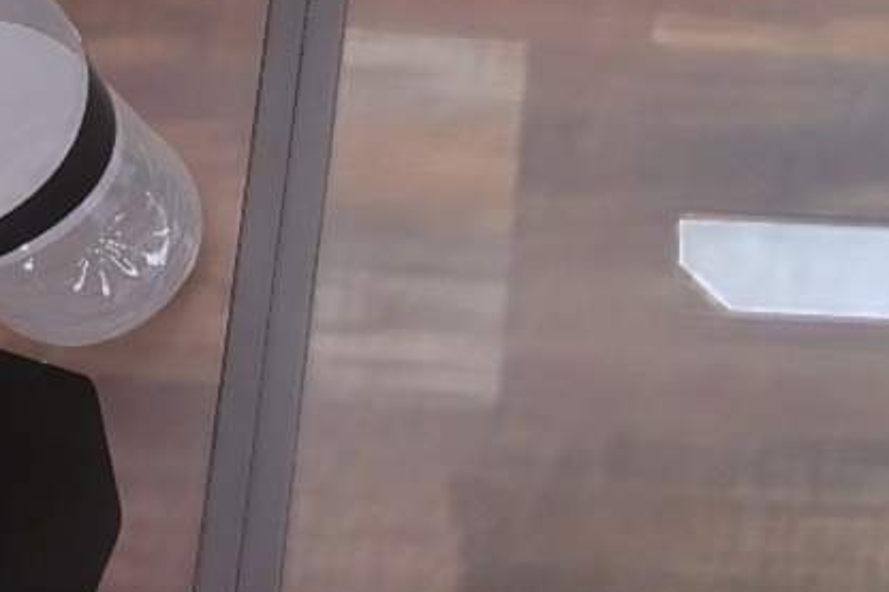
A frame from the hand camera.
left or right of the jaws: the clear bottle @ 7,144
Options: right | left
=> left
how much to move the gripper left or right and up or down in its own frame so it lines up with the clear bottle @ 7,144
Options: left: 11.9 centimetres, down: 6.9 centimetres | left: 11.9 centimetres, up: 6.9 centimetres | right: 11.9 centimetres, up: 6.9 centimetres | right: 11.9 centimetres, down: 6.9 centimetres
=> left: 11.9 centimetres, down: 6.9 centimetres
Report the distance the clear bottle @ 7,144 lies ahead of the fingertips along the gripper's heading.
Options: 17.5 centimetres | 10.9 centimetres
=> 17.5 centimetres
